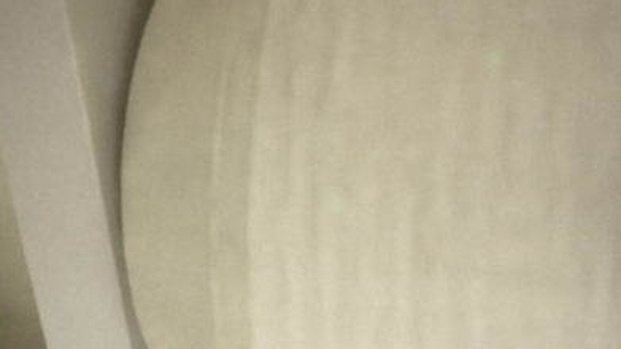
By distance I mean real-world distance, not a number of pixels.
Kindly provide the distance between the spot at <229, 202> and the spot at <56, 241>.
~5.2 centimeters.
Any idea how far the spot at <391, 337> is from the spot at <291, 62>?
~3.9 centimeters.
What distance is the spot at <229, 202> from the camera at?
~12.8 centimeters.
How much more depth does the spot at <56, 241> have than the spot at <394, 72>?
~4.6 centimeters.
